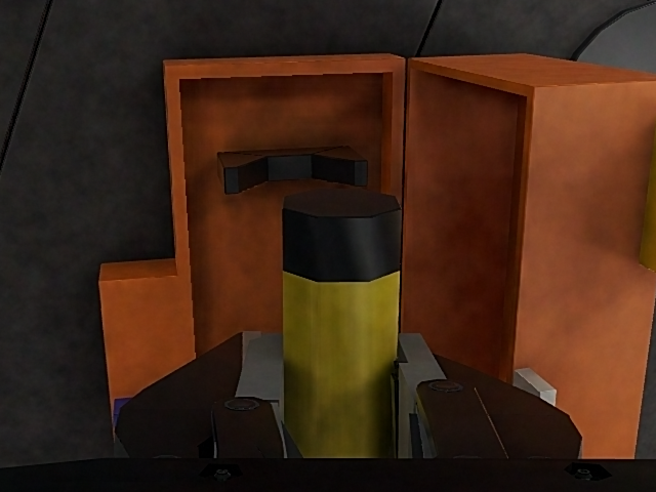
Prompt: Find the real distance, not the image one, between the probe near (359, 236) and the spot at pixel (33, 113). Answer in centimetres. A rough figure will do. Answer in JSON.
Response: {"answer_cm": 10}

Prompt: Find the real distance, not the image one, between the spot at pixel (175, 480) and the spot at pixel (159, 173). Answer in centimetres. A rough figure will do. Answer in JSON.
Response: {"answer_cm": 15}

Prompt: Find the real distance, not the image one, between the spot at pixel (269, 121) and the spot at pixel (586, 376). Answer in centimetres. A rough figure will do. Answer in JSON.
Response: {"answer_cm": 9}

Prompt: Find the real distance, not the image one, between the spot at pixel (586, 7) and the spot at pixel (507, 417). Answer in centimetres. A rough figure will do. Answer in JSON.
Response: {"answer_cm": 13}

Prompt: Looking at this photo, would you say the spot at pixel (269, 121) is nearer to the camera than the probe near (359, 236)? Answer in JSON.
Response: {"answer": false}

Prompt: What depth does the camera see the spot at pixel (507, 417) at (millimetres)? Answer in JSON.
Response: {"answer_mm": 108}

